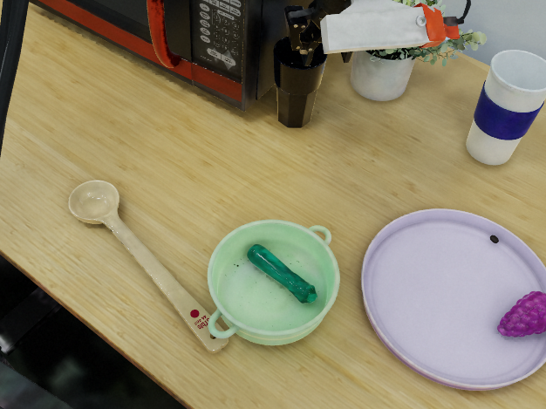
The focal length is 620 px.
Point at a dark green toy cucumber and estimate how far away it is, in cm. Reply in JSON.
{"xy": [308, 296], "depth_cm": 74.7}
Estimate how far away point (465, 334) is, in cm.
75.0
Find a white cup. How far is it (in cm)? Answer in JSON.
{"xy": [494, 132], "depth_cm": 88.4}
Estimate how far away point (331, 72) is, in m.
1.06
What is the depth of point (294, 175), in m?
0.90
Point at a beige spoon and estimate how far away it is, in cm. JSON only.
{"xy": [85, 206], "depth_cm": 83.9}
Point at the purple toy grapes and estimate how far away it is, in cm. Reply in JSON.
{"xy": [526, 321], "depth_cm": 73.1}
